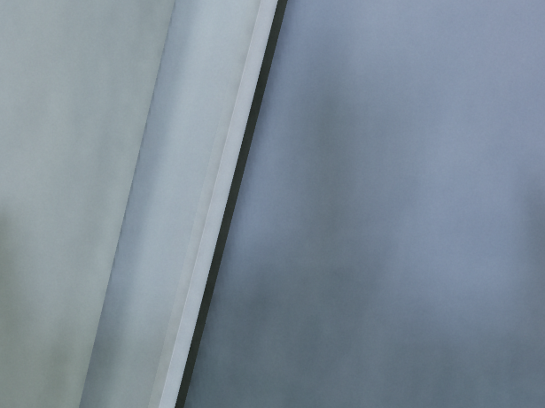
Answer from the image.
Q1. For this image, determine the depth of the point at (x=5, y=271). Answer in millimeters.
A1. About 188 millimeters from the camera.

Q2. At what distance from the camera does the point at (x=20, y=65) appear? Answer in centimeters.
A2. It's roughly 17.7 centimeters from the lens.

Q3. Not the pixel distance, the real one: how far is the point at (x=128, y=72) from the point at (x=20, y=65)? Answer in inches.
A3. Estimated: 0.8 inches.

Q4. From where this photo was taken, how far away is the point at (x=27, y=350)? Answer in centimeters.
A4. 19.6 centimeters from the camera.

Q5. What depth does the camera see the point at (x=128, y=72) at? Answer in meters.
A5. 0.190 meters from the camera.

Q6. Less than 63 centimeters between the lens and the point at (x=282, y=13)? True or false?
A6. true

